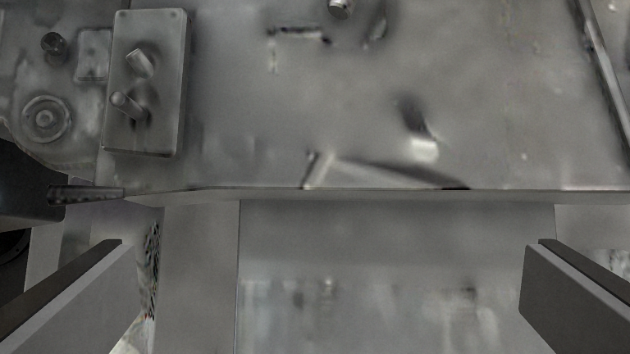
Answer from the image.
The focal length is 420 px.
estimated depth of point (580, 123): 19.6 centimeters
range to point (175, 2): 20.9 centimeters
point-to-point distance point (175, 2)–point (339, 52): 8.6 centimeters
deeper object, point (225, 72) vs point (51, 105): Point (51, 105)
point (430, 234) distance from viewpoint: 22.7 centimeters
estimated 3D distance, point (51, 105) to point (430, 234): 23.0 centimeters
